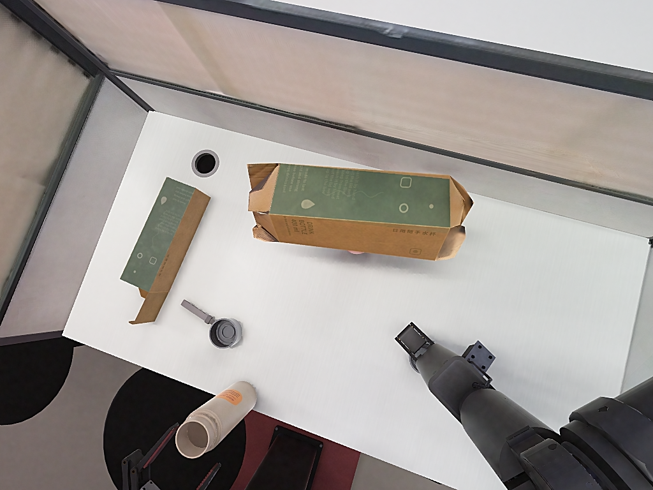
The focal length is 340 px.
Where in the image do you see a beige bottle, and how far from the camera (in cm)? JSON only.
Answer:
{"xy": [198, 430], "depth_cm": 50.0}

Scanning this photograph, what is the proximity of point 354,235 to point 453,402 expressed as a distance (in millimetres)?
209

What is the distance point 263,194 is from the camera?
412 millimetres

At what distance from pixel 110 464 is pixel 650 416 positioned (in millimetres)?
1209

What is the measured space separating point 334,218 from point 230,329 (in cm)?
36.3

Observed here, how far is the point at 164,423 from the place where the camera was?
0.932 m

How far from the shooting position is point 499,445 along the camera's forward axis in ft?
0.687

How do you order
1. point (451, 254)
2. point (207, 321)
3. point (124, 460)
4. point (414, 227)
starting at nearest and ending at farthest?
point (414, 227)
point (451, 254)
point (124, 460)
point (207, 321)

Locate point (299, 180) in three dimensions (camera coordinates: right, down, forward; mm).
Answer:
(-33, -78, 407)

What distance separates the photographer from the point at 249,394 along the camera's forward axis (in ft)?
1.922

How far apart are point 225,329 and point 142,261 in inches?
7.71

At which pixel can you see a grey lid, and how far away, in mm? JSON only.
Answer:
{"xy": [225, 329], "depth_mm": 638}

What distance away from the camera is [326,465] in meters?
1.245

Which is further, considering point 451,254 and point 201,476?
point 201,476

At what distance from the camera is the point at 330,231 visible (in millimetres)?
418

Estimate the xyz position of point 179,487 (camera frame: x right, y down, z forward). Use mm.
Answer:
(-397, 655, 907)

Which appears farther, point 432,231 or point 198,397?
point 198,397

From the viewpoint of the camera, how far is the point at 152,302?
2.059 ft

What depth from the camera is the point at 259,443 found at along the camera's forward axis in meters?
1.282
